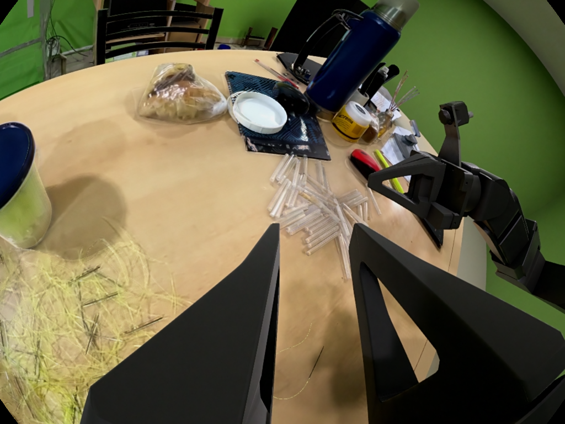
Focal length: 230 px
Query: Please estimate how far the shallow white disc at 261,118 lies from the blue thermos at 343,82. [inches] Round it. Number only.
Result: 8
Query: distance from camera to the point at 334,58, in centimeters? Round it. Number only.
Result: 40
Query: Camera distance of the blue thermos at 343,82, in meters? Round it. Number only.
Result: 0.42
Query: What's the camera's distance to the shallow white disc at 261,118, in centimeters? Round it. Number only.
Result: 39
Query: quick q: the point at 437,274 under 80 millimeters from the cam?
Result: Yes
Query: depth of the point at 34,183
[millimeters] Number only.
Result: 127
